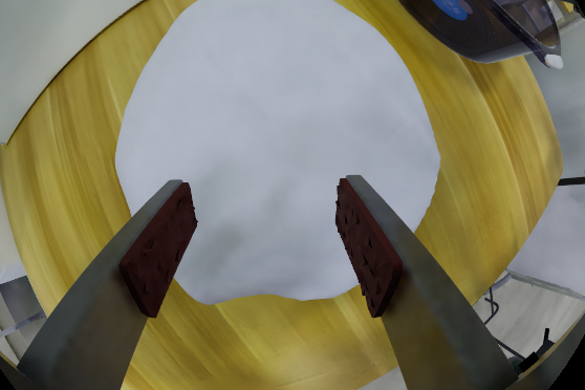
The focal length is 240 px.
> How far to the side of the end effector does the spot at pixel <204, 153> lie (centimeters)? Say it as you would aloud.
Five centimetres left.
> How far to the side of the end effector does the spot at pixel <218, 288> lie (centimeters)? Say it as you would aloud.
Three centimetres left.
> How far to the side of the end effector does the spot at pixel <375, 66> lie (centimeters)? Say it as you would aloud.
Nine centimetres right.
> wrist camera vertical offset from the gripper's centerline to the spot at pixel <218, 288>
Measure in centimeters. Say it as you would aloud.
Eight centimetres down.
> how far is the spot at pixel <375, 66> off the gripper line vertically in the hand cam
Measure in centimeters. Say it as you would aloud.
Six centimetres up.
